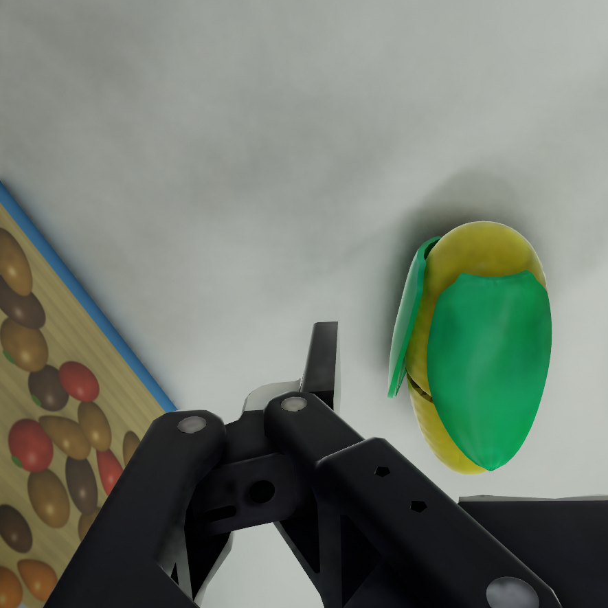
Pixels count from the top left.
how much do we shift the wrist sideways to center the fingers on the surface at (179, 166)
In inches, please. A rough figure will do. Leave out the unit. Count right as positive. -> -3
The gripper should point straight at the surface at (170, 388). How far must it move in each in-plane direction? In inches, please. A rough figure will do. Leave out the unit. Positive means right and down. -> -4, 1
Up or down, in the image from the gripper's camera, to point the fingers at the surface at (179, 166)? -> up
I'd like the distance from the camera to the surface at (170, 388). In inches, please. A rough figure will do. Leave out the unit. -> 9
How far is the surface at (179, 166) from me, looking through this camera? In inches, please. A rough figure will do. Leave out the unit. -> 7
